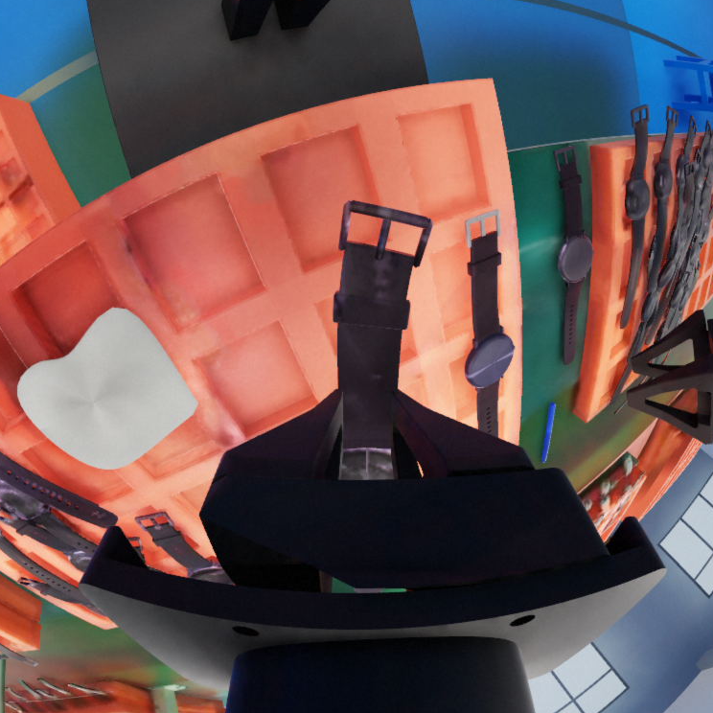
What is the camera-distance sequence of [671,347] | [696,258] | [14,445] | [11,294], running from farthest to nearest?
[696,258] → [671,347] → [14,445] → [11,294]

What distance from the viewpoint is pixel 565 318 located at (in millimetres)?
326

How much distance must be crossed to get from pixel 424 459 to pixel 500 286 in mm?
192

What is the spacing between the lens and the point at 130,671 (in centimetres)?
40.0

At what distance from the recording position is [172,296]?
0.567 ft

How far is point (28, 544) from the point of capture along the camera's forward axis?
0.18 m

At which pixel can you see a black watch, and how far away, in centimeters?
(371, 357), 12.8 centimeters

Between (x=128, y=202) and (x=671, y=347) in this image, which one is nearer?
(x=128, y=202)

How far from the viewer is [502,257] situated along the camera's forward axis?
227 mm

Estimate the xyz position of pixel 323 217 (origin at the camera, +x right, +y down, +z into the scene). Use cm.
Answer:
(-1.7, -7.4, 18.4)

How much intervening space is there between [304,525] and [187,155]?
0.510 feet

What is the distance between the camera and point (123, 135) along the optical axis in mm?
453

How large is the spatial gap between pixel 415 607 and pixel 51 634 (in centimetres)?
63.5

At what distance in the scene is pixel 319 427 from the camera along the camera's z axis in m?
0.09

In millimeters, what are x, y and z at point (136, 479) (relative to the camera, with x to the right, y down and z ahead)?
(-143, 81, 200)

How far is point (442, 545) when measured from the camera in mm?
52

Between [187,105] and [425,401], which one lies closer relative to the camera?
[425,401]

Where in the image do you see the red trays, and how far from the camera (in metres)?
(136, 691), 0.426 metres

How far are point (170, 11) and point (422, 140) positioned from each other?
24.13 inches
